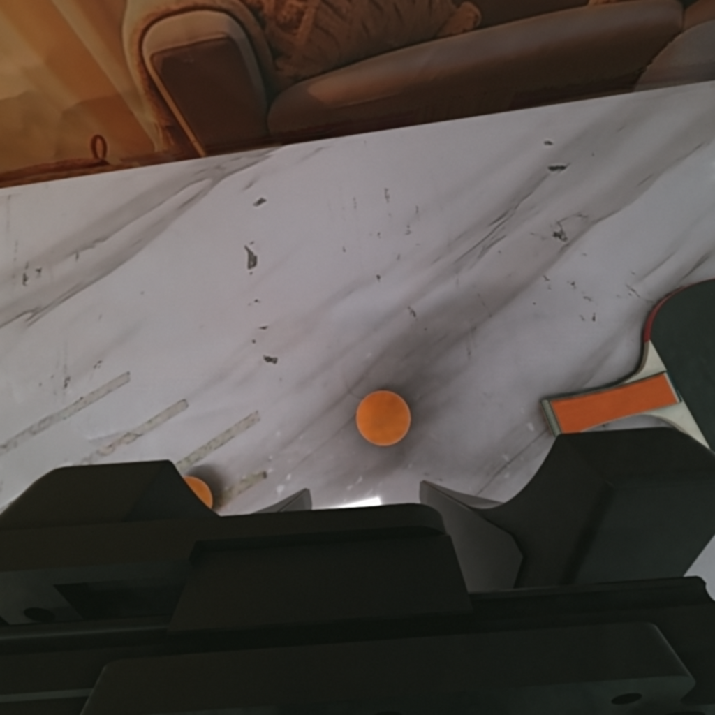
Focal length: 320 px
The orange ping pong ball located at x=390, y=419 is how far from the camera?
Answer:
approx. 0.218 metres
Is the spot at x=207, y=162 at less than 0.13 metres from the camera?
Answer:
no
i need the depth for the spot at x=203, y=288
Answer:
approx. 0.285 metres
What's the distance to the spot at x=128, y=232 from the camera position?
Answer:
approx. 0.298 metres
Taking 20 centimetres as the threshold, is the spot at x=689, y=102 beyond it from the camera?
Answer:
yes
